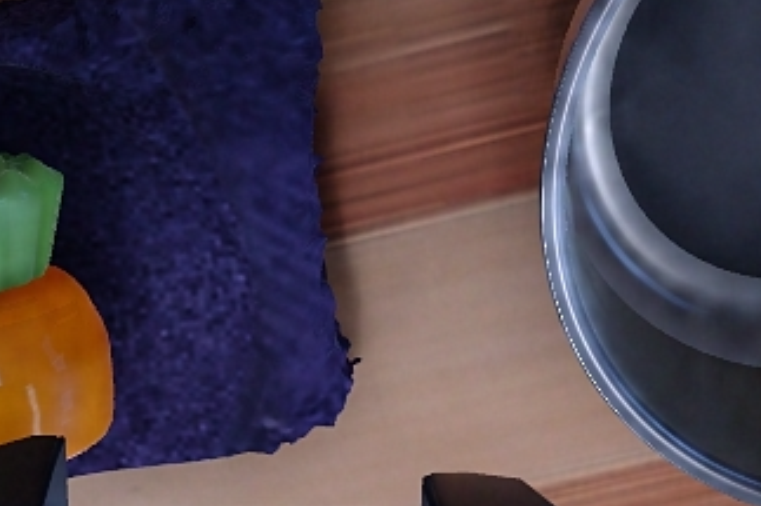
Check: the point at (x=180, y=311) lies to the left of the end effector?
yes
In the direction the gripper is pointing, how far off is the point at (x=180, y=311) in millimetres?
55 millimeters
